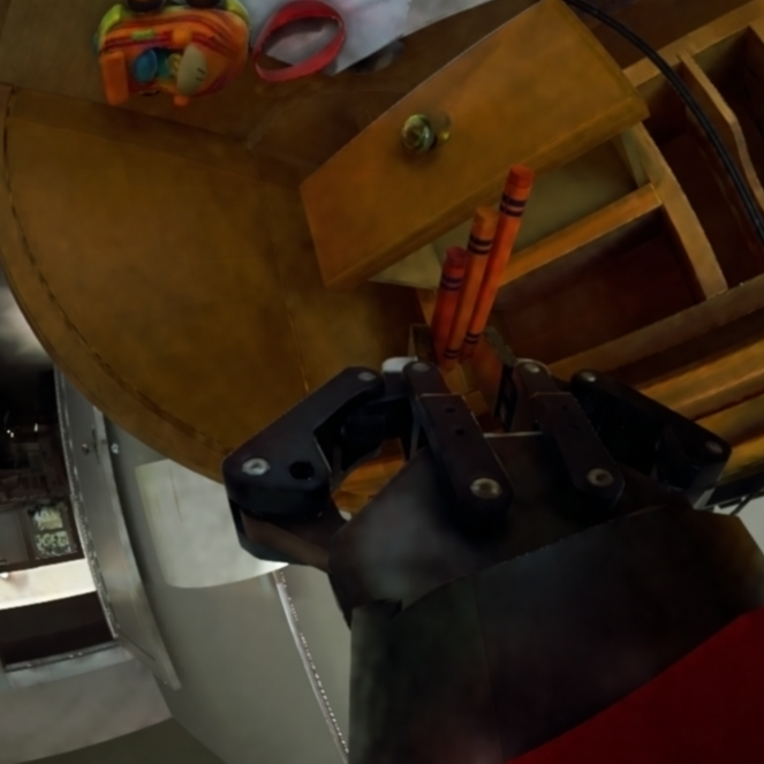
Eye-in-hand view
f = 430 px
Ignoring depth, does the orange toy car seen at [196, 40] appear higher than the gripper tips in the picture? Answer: Yes.
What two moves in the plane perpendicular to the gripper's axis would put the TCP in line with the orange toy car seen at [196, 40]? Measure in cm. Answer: 15.0cm left / 16.7cm up.
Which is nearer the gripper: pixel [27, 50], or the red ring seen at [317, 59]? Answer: The red ring seen at [317, 59].
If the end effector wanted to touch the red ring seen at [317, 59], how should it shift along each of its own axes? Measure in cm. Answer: 7.3cm left / 16.6cm up / 21.9cm forward.
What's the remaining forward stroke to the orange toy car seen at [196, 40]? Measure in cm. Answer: 13.2cm.
